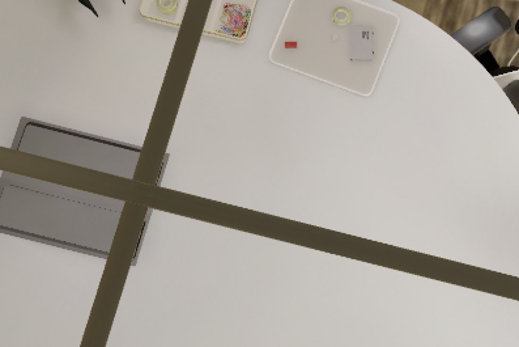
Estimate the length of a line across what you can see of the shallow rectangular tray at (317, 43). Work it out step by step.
True size ≈ 30.1 cm
Opposite edges: (283, 19), (386, 57)
Size in pixels = √((386 − 283)² + (57 − 19)²) = 110 px
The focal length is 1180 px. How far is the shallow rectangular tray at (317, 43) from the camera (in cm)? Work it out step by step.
Distance from the camera = focal length × true size / size in pixels = 1180 × 30.1 / 110 = 322.9 cm
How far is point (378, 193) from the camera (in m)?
3.157
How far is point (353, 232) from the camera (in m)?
3.126
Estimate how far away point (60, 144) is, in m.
3.113
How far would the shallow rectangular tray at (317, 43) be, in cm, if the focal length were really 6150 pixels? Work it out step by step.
Distance from the camera = focal length × true size / size in pixels = 6150 × 30.1 / 110 = 1682.9 cm
